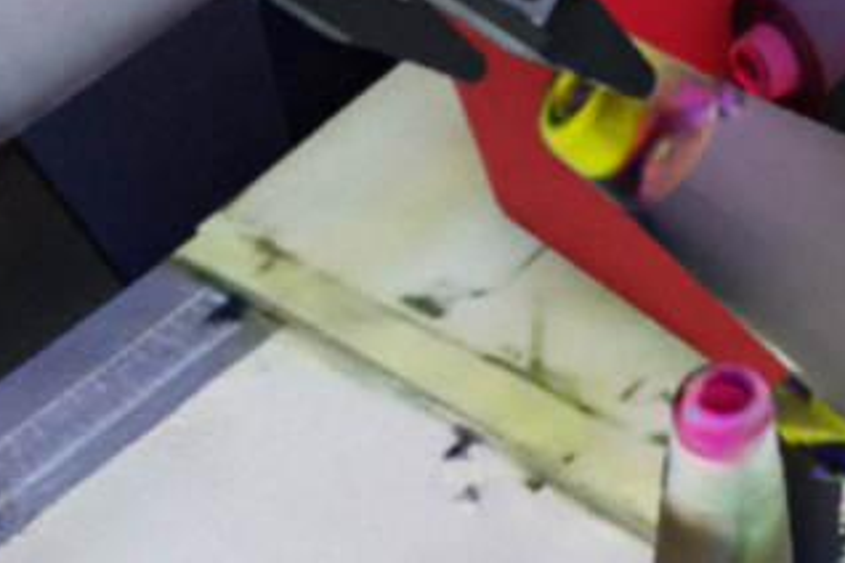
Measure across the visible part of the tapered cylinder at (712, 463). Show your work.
Physical size ≈ 3.1 cm
Edge pixels: (664, 463), (780, 463)
Size in pixels = 780 - 664 = 116 px
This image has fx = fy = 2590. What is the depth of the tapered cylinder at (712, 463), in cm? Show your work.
Distance from the camera = focal length × physical size / size in pixels = 2590 × 3.1 / 116 = 69.2 cm
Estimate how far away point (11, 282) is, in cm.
135.4
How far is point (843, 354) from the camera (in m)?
0.603
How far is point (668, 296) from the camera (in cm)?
91.6
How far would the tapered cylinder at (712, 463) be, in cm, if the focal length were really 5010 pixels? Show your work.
Distance from the camera = focal length × physical size / size in pixels = 5010 × 3.1 / 116 = 133.9 cm
